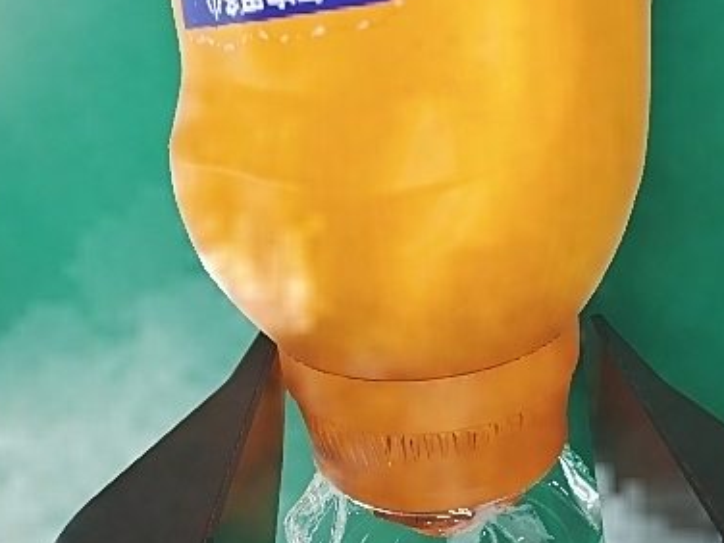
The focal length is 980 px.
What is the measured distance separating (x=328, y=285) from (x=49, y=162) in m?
0.216

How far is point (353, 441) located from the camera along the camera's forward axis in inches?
6.55

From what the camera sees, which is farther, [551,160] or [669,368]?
[669,368]

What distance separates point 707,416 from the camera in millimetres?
154

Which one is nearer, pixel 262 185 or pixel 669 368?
pixel 262 185

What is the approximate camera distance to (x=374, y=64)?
12.9 centimetres

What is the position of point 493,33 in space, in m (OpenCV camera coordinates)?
(0.017, -0.030, 0.124)

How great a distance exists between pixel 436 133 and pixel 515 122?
11 millimetres

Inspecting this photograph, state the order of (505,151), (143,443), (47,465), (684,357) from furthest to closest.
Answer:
(47,465), (143,443), (684,357), (505,151)

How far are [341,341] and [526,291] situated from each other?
2.9 centimetres

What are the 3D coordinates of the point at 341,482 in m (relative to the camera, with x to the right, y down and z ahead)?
(-0.004, 0.038, 0.176)

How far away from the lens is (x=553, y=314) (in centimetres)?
15.1

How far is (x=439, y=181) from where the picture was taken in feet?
0.421

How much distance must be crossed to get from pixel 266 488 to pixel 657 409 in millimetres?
67

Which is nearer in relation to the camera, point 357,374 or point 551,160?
point 551,160

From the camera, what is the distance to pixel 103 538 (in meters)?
0.127

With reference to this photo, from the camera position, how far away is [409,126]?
129 millimetres

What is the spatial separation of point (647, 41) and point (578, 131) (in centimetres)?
2.3

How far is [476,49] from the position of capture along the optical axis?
12.4 cm

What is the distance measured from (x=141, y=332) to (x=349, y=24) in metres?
0.215

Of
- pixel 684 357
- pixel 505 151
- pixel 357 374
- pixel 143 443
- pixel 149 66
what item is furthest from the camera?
pixel 143 443

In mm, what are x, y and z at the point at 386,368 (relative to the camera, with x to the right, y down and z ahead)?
(4, 15, 152)

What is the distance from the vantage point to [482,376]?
0.156m
